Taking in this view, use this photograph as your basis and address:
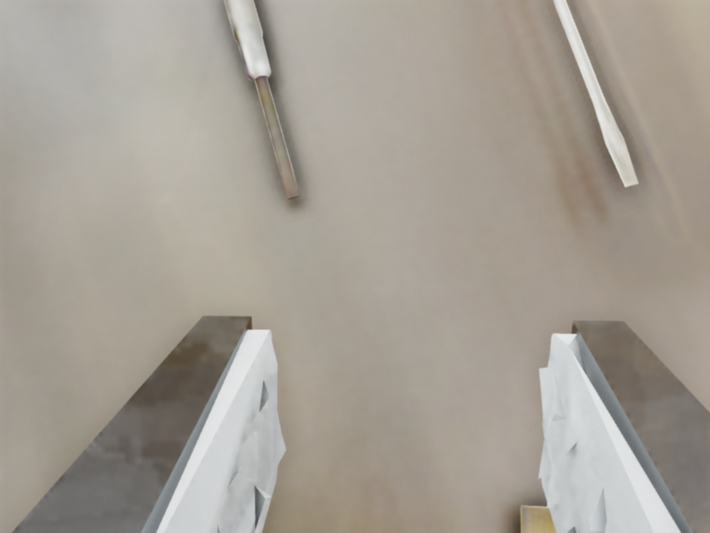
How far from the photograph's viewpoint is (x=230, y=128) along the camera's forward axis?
0.449 feet

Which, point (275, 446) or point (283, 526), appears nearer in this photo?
point (275, 446)

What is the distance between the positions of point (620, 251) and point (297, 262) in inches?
2.17

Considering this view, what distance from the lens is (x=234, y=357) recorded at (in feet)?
0.205

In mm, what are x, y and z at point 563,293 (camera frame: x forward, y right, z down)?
(130, 35, 5)

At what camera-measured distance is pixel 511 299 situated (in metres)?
0.130

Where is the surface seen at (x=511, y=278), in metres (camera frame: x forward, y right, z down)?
(0.131, 0.026, 0.002)

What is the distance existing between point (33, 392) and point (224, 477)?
8.6cm

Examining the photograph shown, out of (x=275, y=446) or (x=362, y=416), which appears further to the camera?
(x=362, y=416)

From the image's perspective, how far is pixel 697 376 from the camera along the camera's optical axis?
12.7 cm

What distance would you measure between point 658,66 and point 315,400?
8.7cm

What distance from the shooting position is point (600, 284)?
131 mm

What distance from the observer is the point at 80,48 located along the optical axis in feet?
0.460

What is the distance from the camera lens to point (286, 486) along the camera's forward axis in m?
0.120

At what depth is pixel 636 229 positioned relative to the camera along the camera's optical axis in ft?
0.440
